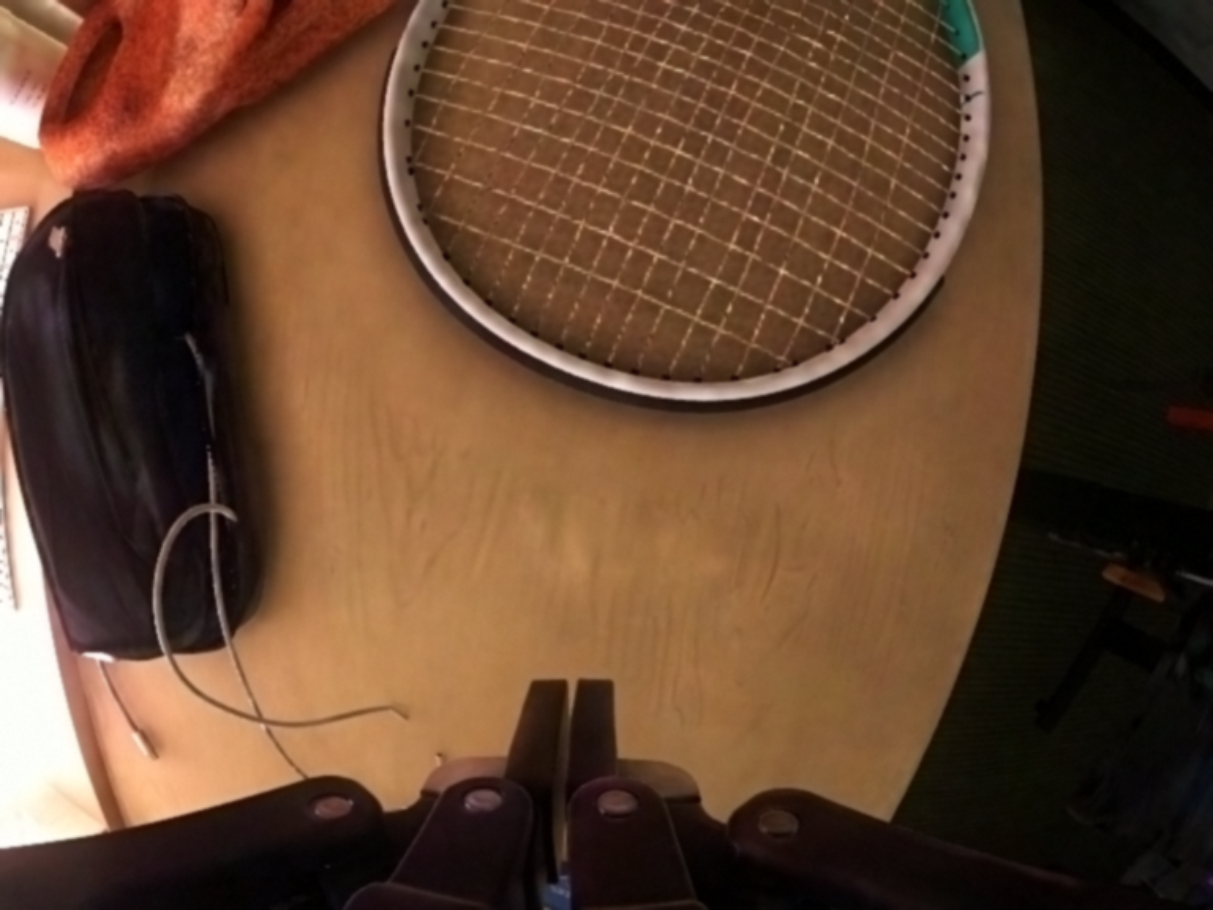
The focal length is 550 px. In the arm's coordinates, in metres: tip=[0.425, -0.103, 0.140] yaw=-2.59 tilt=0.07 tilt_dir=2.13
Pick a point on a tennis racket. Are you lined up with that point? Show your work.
Tennis racket: pixel (907, 296)
Spot straight below the gripper: (590, 545)
Offset right in the picture ≈ 0.132 m
Offset up in the picture ≈ 0.108 m
Picture right, in the arm's axes = (cos(yaw), sin(yaw)) = (cos(-2.59), sin(-2.59)) = (-0.852, -0.524)
Picture up, in the arm's axes = (-sin(yaw), cos(yaw)) = (0.524, -0.852)
Move = offset right × picture right + offset up × picture up = 0.132 × (-0.852, -0.524) + 0.108 × (0.524, -0.852) = (-0.056, -0.161) m
New position = tip + move = (0.425, -0.103) + (-0.056, -0.161) = (0.369, -0.264) m
Distance to move = √((-0.056)² + (-0.161)²) = 0.170 m
Lined up (within 0.02 m)? 0.170 ≥ 0.02, so no
